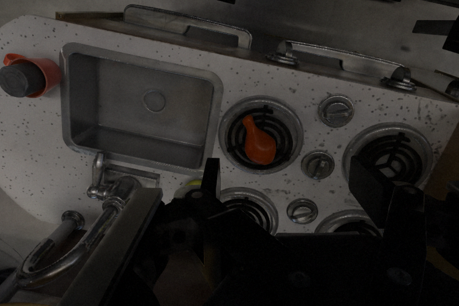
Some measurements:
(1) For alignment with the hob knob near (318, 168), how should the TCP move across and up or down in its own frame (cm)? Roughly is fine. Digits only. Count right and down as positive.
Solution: 10, 13
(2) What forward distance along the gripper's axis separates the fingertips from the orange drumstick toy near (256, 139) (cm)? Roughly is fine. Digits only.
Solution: 23
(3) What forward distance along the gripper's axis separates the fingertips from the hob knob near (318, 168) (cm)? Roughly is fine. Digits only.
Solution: 25
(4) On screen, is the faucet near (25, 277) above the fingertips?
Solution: no
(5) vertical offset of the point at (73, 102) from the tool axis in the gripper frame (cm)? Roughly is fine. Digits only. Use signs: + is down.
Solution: 4
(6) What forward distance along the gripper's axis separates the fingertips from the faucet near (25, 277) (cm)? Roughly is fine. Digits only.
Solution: 12
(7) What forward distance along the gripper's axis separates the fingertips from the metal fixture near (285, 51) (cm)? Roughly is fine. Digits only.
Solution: 29
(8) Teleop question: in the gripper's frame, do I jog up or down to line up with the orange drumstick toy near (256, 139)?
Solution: down
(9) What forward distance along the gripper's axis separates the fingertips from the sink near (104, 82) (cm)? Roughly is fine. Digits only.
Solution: 36
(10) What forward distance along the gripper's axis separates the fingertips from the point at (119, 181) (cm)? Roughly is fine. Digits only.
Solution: 26
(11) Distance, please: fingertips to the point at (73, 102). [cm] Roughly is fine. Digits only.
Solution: 42
